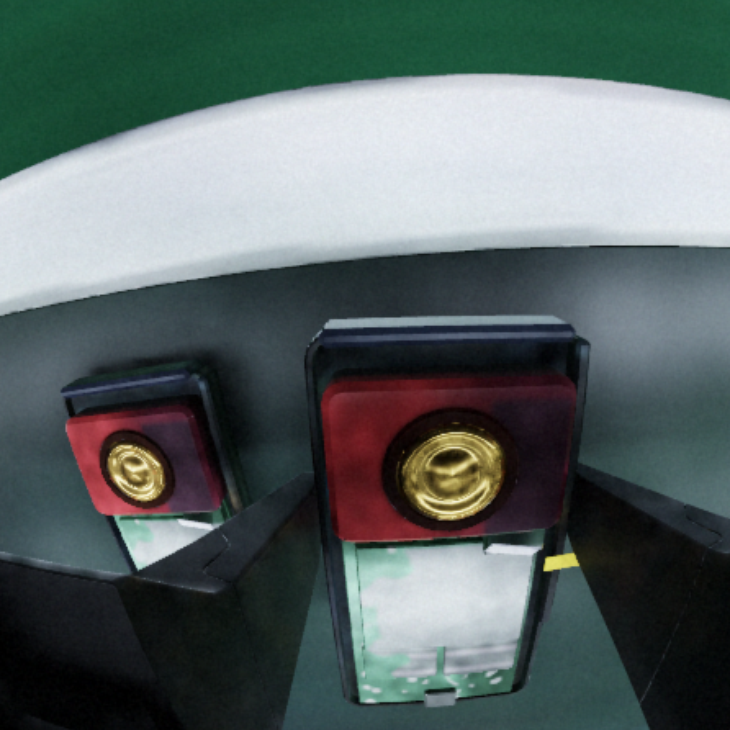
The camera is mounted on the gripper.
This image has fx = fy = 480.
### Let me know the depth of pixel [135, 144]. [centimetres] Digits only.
12.0

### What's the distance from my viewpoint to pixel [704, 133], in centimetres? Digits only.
10.8

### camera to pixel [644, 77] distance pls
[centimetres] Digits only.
10.9

